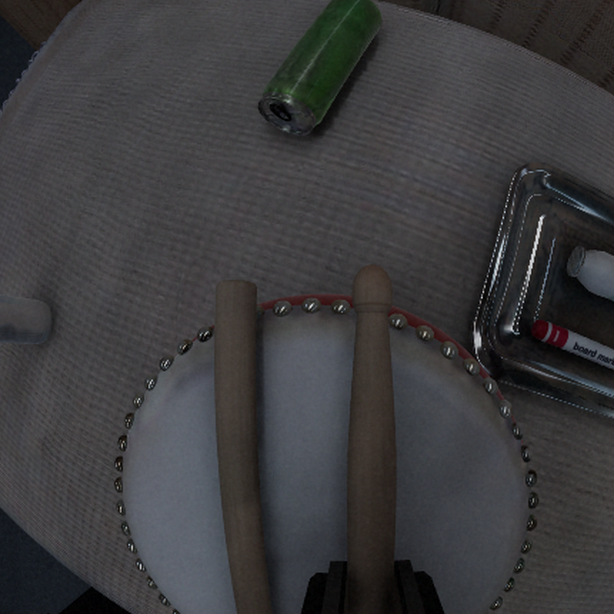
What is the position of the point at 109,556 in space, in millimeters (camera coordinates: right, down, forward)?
(-215, 247, 291)

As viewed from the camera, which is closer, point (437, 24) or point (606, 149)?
point (606, 149)

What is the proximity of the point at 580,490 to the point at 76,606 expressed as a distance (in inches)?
24.80

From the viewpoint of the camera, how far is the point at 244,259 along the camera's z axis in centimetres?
29.9

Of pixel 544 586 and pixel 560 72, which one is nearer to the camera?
pixel 544 586

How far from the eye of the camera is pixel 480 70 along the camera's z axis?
0.950ft

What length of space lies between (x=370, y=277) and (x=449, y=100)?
27.2cm

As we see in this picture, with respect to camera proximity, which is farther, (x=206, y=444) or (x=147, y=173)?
(x=147, y=173)

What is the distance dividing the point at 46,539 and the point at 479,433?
1.538 feet

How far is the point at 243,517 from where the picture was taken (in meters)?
0.13

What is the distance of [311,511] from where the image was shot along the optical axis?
0.14m

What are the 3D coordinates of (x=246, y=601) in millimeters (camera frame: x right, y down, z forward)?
(-32, 128, 128)

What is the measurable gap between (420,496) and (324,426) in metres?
0.05

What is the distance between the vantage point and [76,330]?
0.32m

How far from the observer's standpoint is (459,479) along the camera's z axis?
137 mm

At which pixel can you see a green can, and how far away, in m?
(311, 87), 0.256 m

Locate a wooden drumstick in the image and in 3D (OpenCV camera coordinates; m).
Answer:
[373, 436], at (0.020, 0.040, 0.110)

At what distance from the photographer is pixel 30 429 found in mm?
320

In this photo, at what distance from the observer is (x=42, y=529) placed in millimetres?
308
